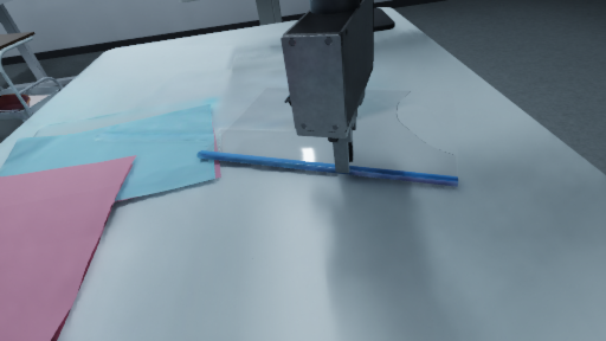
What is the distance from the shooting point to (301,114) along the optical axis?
27.5 cm

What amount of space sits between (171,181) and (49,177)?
0.606 feet

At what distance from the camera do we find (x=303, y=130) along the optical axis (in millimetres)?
285

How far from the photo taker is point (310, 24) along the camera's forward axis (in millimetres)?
257

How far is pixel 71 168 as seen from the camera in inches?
18.53

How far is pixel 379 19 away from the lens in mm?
817

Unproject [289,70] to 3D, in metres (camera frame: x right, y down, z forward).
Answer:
(-0.010, -0.075, 0.254)

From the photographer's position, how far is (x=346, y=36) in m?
0.243

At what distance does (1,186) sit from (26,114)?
1.583 meters

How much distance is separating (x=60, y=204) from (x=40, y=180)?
8.5 centimetres

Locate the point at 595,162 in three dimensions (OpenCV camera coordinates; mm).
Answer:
(1242, -33, 1440)

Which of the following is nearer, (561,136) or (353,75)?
(353,75)

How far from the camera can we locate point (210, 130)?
20.06 inches

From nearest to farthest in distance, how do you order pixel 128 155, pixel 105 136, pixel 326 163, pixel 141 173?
pixel 326 163 < pixel 141 173 < pixel 128 155 < pixel 105 136

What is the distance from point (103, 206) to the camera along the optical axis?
1.276ft

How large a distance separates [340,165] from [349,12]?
159 millimetres

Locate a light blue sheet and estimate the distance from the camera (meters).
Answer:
[174, 147], 0.484 meters

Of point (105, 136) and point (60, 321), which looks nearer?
point (60, 321)

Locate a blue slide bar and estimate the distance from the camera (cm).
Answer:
(321, 166), 39.7 cm
